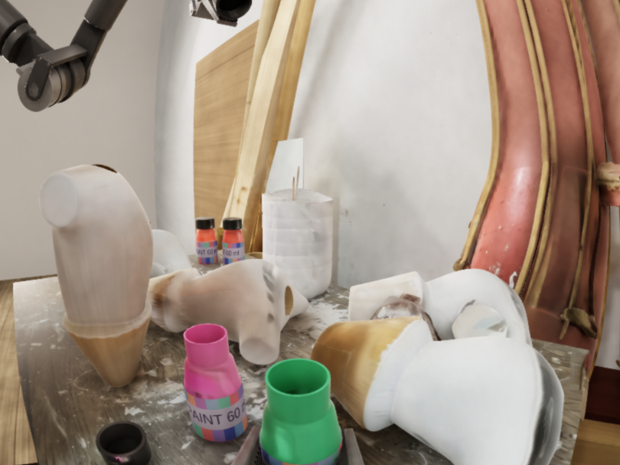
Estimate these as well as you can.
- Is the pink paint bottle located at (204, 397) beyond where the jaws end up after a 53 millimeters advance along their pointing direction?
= no
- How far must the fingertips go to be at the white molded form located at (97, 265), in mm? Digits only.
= 176
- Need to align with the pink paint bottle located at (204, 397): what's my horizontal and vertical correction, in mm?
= 62 left; 13 up
